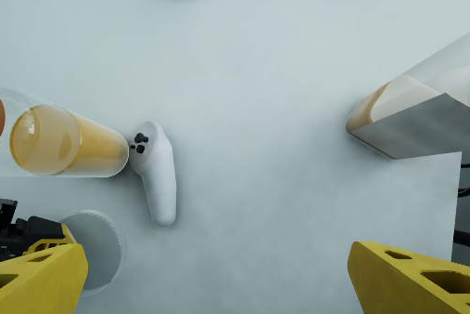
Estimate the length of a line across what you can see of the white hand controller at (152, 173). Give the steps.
True size: about 13.1 cm
Opposite edges: (146, 120), (158, 226)
Size in pixels = sqrt((158 - 146)^2 + (226 - 120)^2) = 107 px
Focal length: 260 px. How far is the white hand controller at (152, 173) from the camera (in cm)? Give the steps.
Distance from the camera = focal length * true size / size in pixels = 260 * 13.1 / 107 = 31.8 cm
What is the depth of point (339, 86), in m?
0.349
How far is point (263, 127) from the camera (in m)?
0.348
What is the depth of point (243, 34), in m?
0.362
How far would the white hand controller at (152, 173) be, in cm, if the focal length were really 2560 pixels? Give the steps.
Distance from the camera = focal length * true size / size in pixels = 2560 * 13.1 / 107 = 313.4 cm
